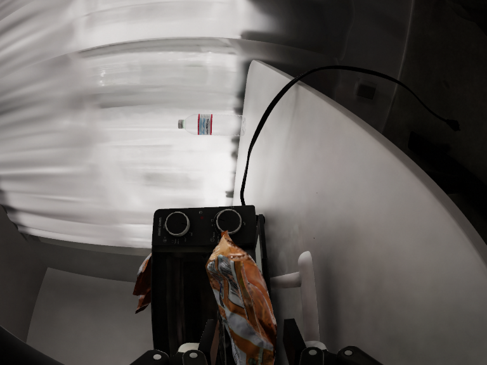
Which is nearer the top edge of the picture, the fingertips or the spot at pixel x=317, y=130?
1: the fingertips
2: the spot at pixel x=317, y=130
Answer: 2
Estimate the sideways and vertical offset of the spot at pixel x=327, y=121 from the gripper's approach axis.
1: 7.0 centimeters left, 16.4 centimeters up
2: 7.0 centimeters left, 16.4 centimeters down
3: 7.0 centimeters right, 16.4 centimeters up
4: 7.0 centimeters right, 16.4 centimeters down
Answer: 3
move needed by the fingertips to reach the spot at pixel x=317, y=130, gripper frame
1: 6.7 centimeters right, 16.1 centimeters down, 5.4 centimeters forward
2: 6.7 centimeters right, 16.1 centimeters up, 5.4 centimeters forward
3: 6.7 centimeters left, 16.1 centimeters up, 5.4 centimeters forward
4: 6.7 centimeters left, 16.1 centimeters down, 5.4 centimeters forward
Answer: 2
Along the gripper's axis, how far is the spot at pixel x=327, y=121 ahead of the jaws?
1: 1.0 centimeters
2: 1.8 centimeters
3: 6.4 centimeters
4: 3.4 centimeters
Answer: 4
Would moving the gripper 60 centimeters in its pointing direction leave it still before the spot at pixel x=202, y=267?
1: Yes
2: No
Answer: 2
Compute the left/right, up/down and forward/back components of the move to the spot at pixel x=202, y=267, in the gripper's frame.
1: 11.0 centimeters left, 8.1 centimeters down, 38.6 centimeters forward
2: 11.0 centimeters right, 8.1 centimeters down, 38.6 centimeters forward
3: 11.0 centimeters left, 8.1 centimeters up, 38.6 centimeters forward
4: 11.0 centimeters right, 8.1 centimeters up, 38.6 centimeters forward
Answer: 1
